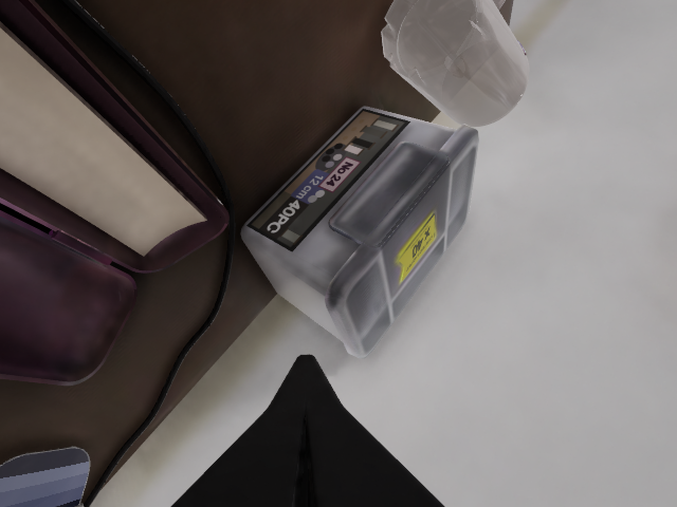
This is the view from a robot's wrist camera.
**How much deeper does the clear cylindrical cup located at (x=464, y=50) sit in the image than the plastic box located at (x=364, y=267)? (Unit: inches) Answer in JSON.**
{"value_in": 1.2}

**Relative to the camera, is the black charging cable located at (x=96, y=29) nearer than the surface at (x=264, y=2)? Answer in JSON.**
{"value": true}

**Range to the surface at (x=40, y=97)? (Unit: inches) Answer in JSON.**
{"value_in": 4.3}

